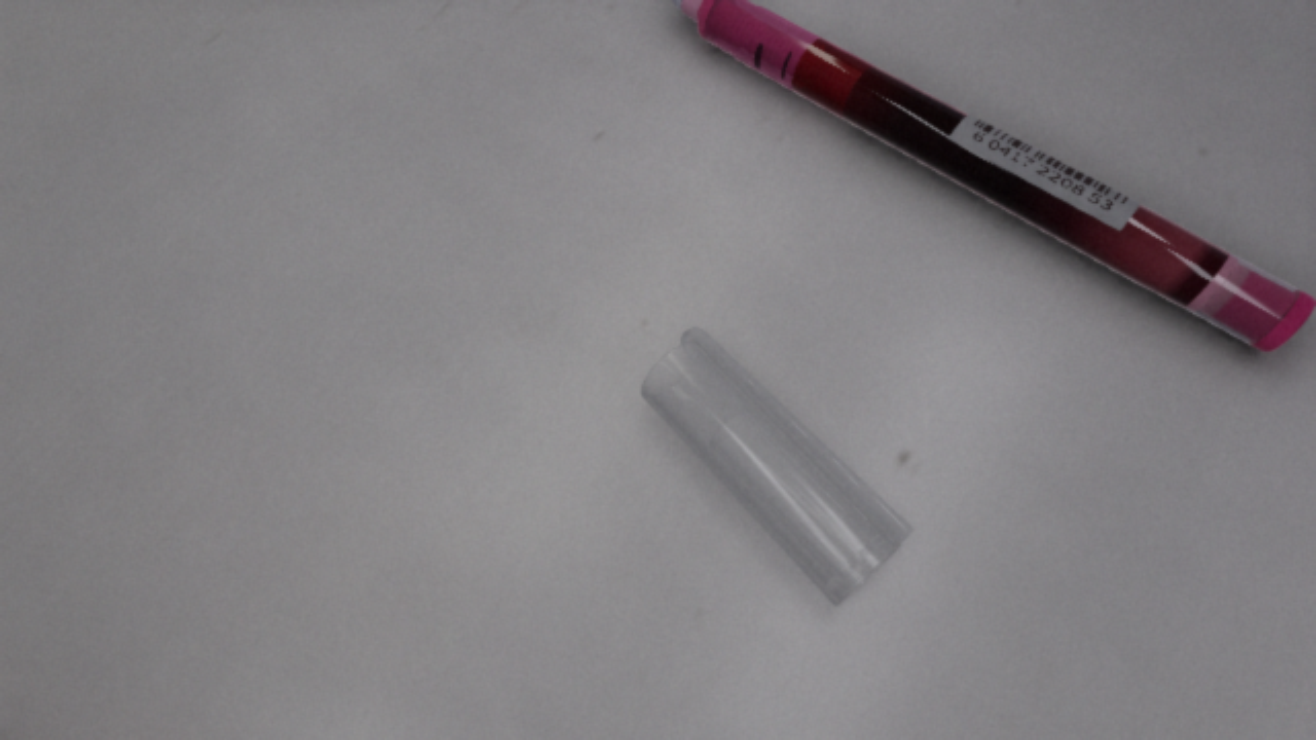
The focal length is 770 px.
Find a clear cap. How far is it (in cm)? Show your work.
Position in the image: (718, 399)
Edges: (663, 355), (876, 569)
Size in pixels = √((876 - 663)² + (569 - 355)²) = 302 px
True size ≈ 3.9 cm
Depth = focal length × true size / size in pixels = 770 × 3.9 / 302 = 9.9 cm
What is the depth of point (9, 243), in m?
0.14
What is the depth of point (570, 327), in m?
0.13
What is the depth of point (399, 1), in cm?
16.4
